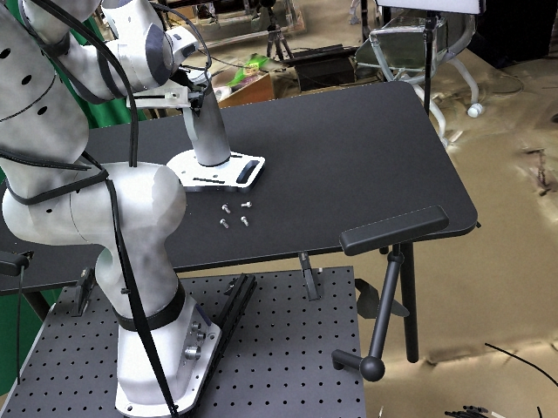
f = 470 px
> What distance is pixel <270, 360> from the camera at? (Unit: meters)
0.834 meters
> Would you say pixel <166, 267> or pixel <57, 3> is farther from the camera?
pixel <166, 267>
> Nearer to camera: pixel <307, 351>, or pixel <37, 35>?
pixel <37, 35>
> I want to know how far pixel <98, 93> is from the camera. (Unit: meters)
0.833 meters
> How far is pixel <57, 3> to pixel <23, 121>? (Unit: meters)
0.217 meters
